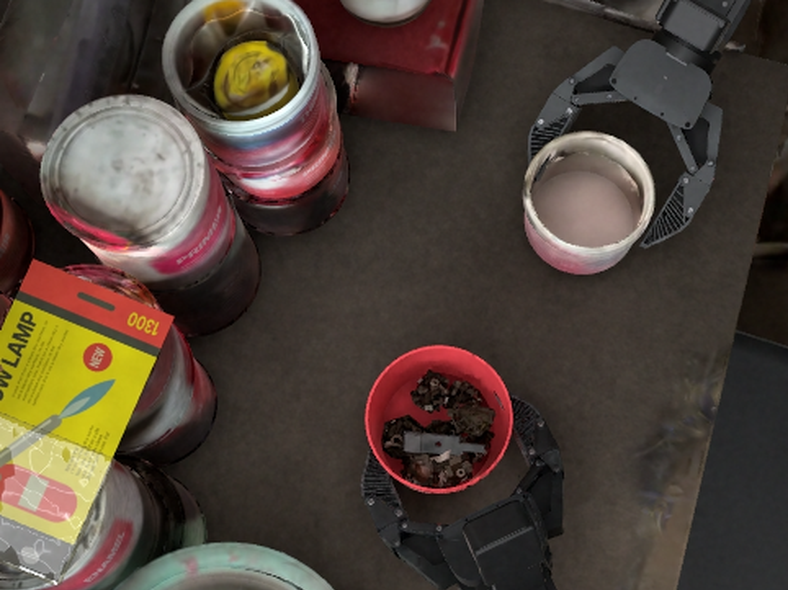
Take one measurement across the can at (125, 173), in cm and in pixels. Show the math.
Actual span ≈ 14.8 cm
Edge pixels: (68, 116), (218, 266)
Apparent span = √((218 - 68)² + (266 - 116)²) = 212 px
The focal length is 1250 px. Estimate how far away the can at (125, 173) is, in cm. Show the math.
Depth = focal length × actual span / apparent span = 1250 × 14.8 / 212 = 87.3 cm
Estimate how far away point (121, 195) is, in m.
0.806
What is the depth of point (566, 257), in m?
1.008
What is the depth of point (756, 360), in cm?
144.8
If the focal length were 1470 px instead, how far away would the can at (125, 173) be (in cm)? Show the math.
Depth = focal length × actual span / apparent span = 1470 × 14.8 / 212 = 102.6 cm
